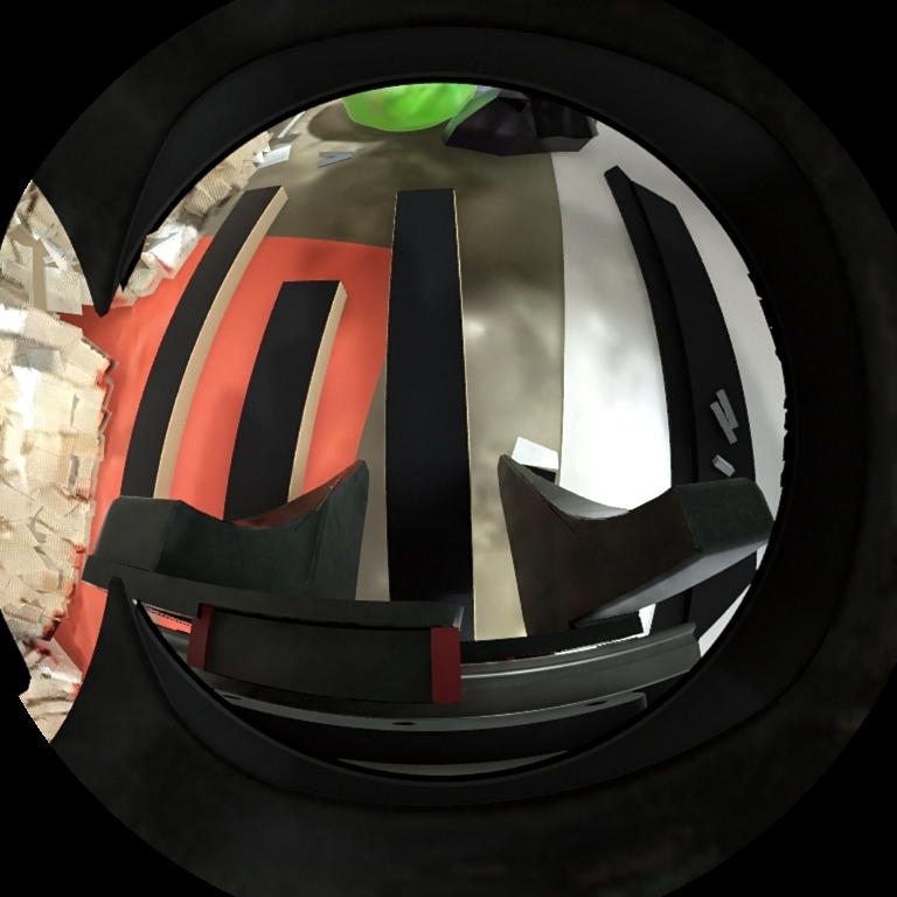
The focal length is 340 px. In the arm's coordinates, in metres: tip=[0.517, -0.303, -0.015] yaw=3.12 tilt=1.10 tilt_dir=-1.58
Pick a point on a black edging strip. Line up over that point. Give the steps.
Black edging strip: at (685, 301)
Spot straight below the gripper: (432, 457)
Gap right in the picture ≈ 0.170 m
Gap up in the picture ≈ 0.100 m
Picture right, in the arm's axes = (cos(yaw), sin(yaw)) = (cos(3.12), sin(3.12)) = (-1.000, 0.022)
Picture up, in the arm's axes = (-sin(yaw), cos(yaw)) = (-0.022, -1.000)
Move = gap right × picture right + gap up × picture up = 0.170 × (-1.000, 0.022) + 0.100 × (-0.022, -1.000) = (-0.172, -0.096) m
Goal = tip + move = (0.517, -0.303) + (-0.172, -0.096) = (0.345, -0.399) m
Length of the move = √((-0.172)² + (-0.096)²) = 0.197 m
Lined up before moving (within 0.02 m)? 0.197 ≥ 0.02, so no
